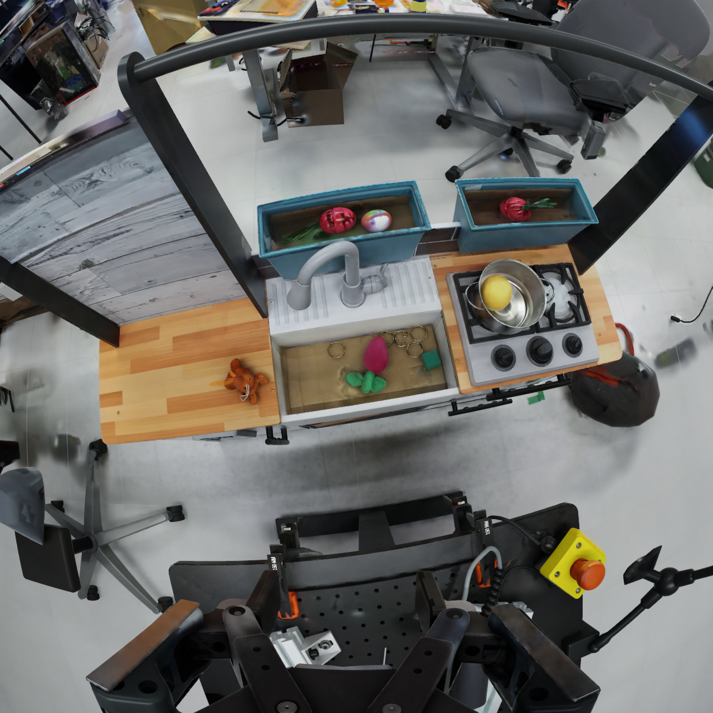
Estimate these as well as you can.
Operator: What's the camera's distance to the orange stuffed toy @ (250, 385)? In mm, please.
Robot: Looks like 613mm.
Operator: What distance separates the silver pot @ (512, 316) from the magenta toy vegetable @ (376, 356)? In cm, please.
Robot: 26.9cm or so.
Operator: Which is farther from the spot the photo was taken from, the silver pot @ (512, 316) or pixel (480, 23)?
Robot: The silver pot @ (512, 316) is more distant.
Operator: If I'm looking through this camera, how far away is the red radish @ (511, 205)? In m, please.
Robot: 0.549m or so.
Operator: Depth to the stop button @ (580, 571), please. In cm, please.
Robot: The depth is 33.9cm.
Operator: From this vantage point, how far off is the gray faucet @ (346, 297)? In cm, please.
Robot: About 64.7cm from the camera.
